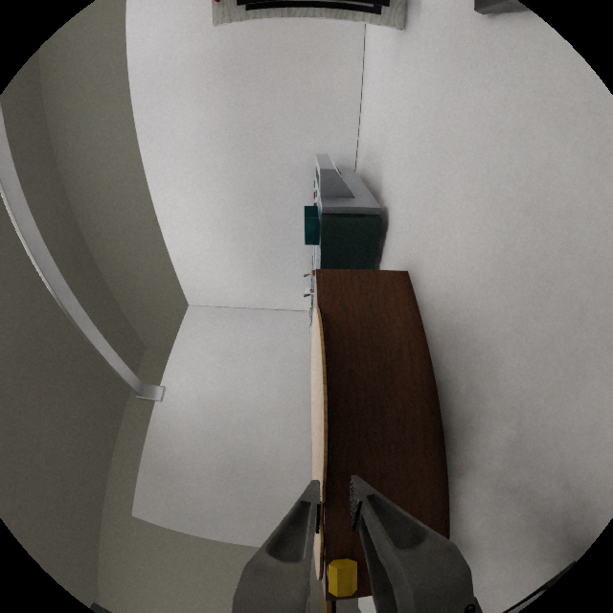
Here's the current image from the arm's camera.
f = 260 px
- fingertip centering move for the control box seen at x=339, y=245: Right by 1 inch / up by 5 inches.
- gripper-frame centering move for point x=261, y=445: It's 4 inches to the left and 10 inches down.
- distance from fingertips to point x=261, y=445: 17 inches.
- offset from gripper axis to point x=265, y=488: Left by 4 inches / down by 12 inches.
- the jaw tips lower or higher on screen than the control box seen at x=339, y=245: Lower.
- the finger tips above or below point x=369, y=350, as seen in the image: Below.
